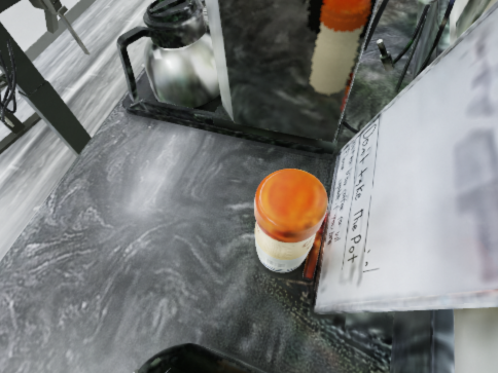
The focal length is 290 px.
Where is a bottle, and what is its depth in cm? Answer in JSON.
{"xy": [288, 253], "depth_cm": 33.5}
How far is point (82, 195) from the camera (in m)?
0.535
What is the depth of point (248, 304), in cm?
40.2
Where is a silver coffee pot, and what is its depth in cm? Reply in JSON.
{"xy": [170, 68], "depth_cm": 51.8}
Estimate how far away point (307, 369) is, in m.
0.356
